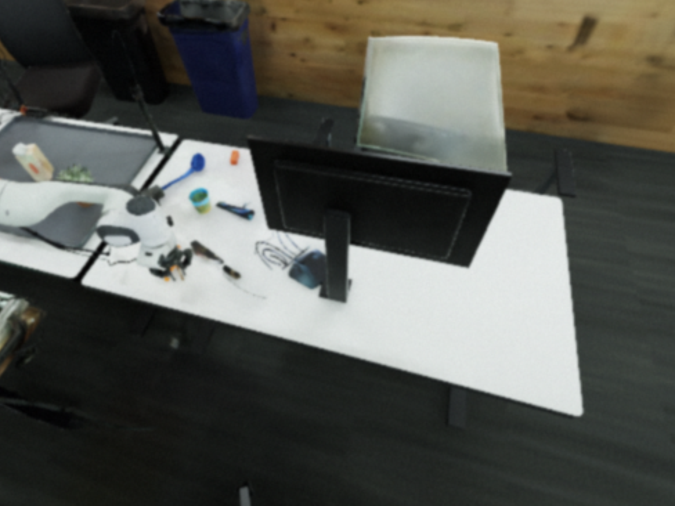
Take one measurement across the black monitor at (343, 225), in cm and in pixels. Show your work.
Actual span ≈ 53.8 cm
Edges: (264, 214), (479, 244)
Apparent span = √((479 - 264)² + (244 - 214)²) = 217 px
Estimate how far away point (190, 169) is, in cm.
162.3
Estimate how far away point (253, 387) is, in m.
1.83
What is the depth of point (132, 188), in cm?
112.8
